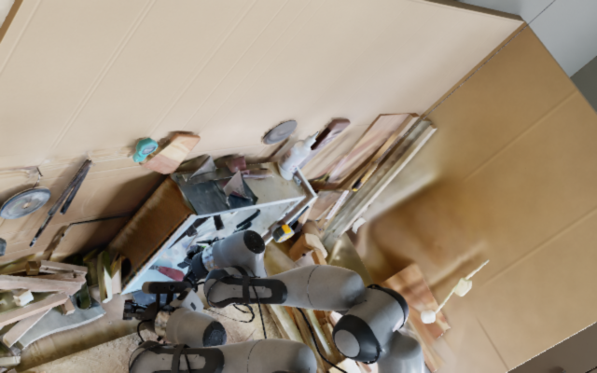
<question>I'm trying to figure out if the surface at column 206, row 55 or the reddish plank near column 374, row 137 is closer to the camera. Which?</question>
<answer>surface at column 206, row 55</answer>
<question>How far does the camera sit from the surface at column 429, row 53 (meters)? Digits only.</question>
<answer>2.04</answer>
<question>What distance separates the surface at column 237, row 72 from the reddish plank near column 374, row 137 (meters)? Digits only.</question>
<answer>1.01</answer>
